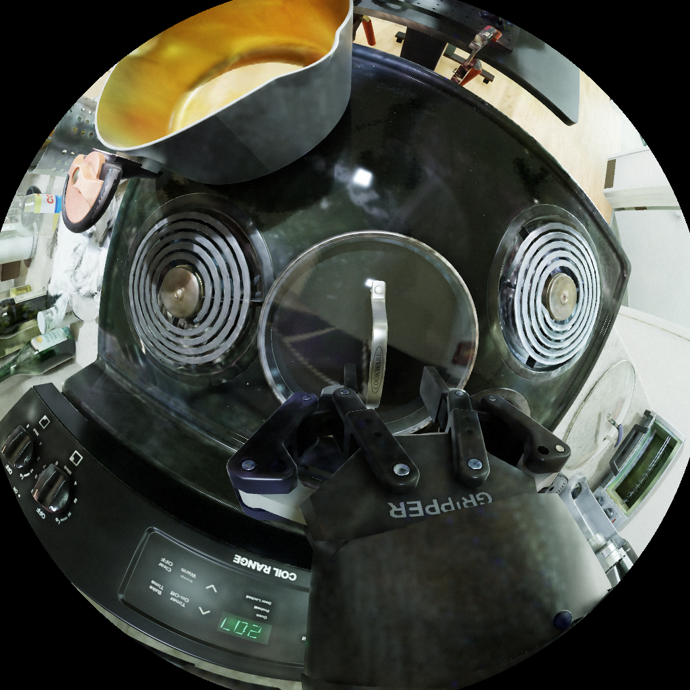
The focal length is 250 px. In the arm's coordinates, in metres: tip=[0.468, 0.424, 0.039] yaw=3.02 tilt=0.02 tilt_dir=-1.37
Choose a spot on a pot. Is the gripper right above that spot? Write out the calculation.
Pot: pixel (239, 87)
Spot straight below the gripper: (383, 362)
Error right in the image: about -0.167 m
Error up in the image: about 0.301 m
Image right, in the arm's axes = (cos(yaw), sin(yaw)) = (cos(3.02), sin(3.02)) = (-0.993, 0.121)
Image up, in the arm's axes = (-sin(yaw), cos(yaw)) = (-0.121, -0.993)
Move = error right * image right + error up * image up = -0.167 * (-0.993, 0.121) + 0.301 * (-0.121, -0.993) = (0.129, -0.319) m
New position = tip + move = (0.468, 0.424) + (0.129, -0.319) = (0.597, 0.105) m
Length of the move = sqrt(0.129^2 + (-0.319)^2) = 0.344 m
Lined up (within 0.02 m)? 0.344 >= 0.02, so no
